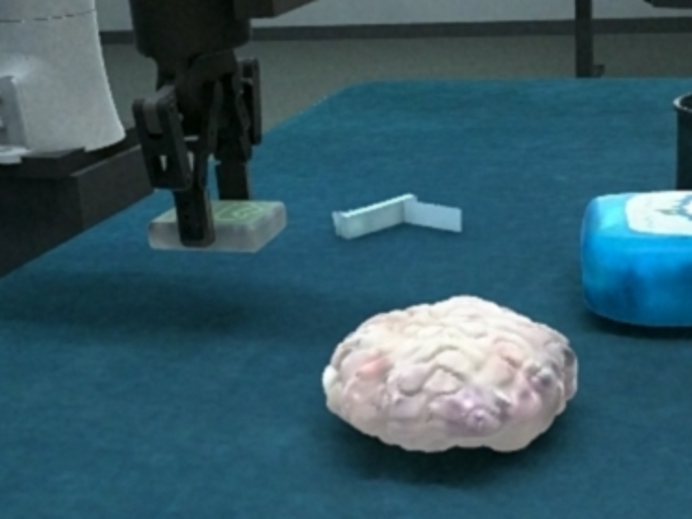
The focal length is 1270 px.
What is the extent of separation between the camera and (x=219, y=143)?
0.859 metres

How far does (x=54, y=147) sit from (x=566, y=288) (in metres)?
0.643

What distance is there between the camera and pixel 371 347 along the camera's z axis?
649mm

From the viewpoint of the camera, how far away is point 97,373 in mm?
783

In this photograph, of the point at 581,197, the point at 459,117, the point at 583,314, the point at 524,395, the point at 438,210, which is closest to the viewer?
the point at 524,395

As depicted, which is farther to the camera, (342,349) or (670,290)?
(670,290)

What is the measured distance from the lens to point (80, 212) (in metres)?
1.307

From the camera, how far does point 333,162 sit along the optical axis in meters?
1.266

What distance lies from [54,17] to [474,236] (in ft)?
1.795

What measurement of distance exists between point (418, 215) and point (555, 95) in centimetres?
53.1

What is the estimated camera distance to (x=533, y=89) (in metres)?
1.548

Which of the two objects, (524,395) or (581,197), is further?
(581,197)

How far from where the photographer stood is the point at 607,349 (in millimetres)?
768

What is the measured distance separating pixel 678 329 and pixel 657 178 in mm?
359

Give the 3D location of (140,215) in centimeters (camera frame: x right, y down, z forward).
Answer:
(-18.3, -3.9, 112.4)

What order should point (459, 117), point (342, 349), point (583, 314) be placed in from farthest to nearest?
point (459, 117), point (583, 314), point (342, 349)

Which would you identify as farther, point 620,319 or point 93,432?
point 620,319

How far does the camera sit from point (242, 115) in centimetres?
83.4

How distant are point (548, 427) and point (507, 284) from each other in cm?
24.8

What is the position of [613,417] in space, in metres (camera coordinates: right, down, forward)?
(0.141, 0.084, 0.680)

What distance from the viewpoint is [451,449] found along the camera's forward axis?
657 mm

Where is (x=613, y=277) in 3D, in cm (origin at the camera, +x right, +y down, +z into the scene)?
(16.1, 1.1, 77.5)

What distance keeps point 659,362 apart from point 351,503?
23.1 centimetres
